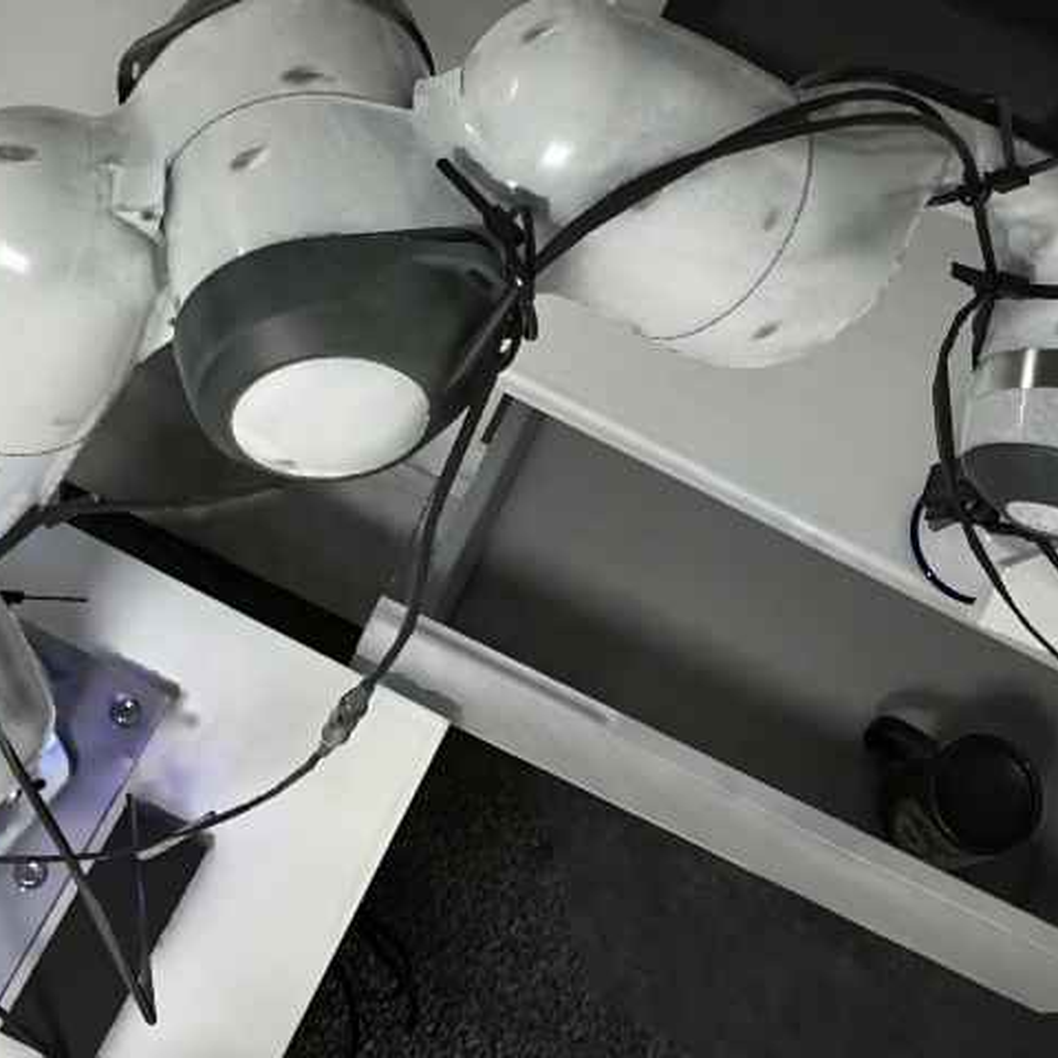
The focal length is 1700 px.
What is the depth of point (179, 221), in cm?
59.3
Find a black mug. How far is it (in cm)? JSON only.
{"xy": [951, 807], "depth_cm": 121.0}
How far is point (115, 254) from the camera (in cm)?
59.9
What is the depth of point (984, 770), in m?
1.22
